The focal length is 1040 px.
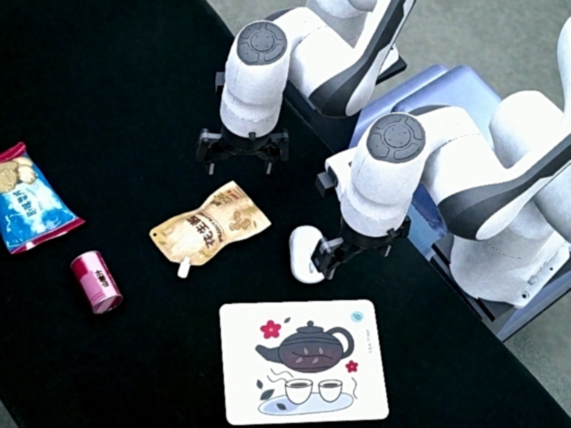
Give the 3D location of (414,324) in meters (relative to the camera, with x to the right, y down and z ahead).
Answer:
(0.219, 0.187, 1.762)

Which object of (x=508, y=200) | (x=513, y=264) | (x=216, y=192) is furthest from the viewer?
(x=216, y=192)

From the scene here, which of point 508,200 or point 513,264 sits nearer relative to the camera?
point 508,200

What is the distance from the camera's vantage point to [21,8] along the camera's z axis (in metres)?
1.976

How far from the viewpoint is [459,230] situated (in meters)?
1.283

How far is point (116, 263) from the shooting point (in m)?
1.746

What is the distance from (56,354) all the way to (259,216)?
0.419 meters

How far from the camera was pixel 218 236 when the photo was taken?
5.823ft

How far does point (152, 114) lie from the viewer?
1.898 meters

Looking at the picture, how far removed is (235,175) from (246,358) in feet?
1.141

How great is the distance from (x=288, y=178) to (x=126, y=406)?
0.505 metres

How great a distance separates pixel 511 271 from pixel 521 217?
0.144 meters

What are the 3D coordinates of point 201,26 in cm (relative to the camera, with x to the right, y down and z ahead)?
(-16.3, -36.3, 201.1)

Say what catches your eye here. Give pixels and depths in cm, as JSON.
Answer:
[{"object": "beige spouted pouch", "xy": [178, 235], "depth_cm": 176.9}, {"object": "blue snack bag", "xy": [23, 215], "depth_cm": 172.5}, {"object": "pink can", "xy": [97, 284], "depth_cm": 166.6}]

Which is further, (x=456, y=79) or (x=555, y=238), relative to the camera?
(x=456, y=79)

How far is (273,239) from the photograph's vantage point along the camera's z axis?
1806mm

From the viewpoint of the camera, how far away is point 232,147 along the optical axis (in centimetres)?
162.1

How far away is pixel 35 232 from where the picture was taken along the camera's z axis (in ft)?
5.686
